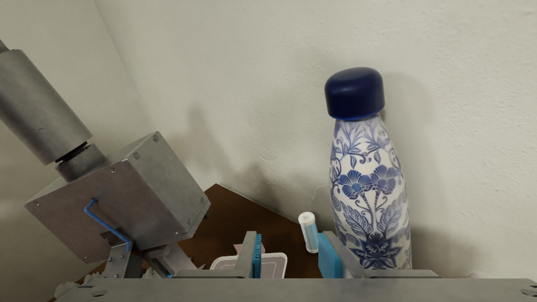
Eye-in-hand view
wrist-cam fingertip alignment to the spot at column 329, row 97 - 36 millimeters to the right and 105 millimeters up
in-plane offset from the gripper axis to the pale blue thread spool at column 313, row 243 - 51 millimeters to the right and 71 millimeters down
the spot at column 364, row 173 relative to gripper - 68 millimeters to the right, 42 millimeters up and 67 millimeters forward
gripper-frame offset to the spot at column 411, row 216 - 144 millimeters to the right, 11 millimeters down and 141 millimeters forward
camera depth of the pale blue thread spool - 432 millimeters
